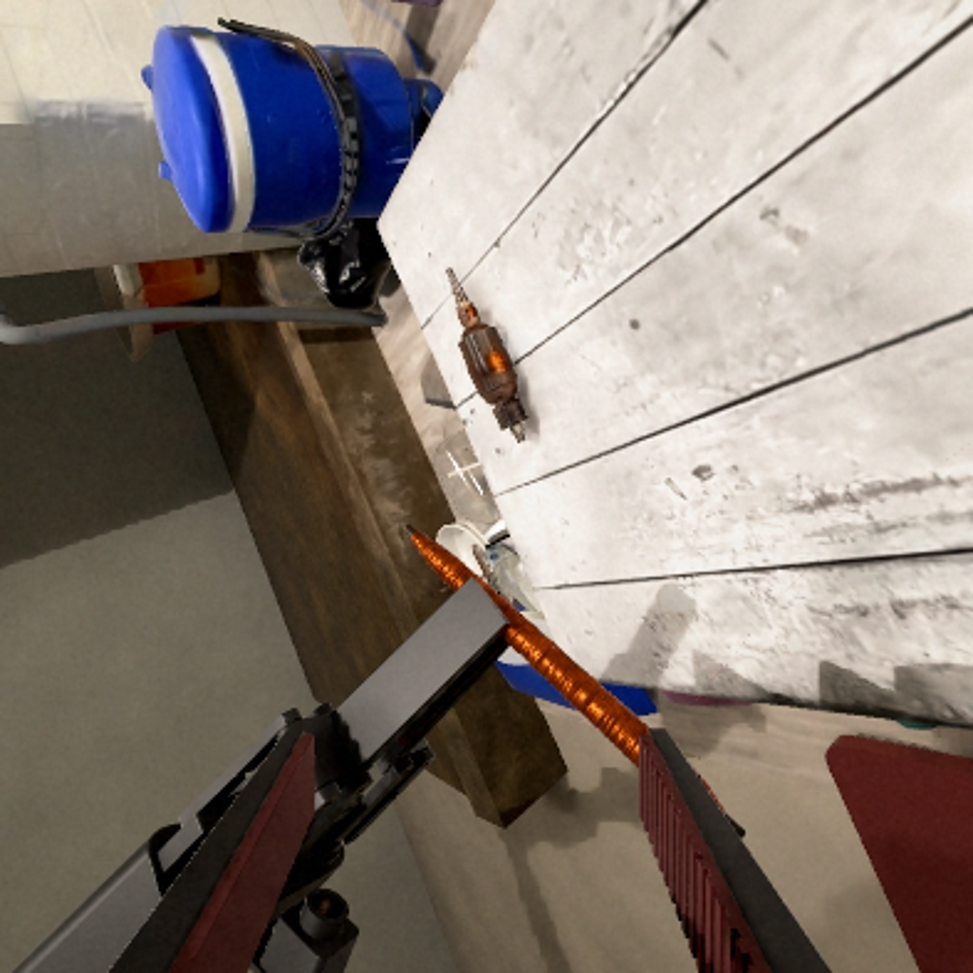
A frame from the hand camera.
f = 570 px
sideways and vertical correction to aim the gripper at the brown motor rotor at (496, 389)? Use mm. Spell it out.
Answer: eleven millimetres to the right, then one hundred eleven millimetres up
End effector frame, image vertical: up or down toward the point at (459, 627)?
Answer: up
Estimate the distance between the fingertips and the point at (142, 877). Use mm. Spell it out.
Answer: one hundred thirty-four millimetres
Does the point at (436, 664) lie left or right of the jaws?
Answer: left
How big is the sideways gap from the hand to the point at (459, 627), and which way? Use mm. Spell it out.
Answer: seven millimetres to the left
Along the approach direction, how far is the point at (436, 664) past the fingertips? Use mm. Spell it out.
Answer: forty-eight millimetres
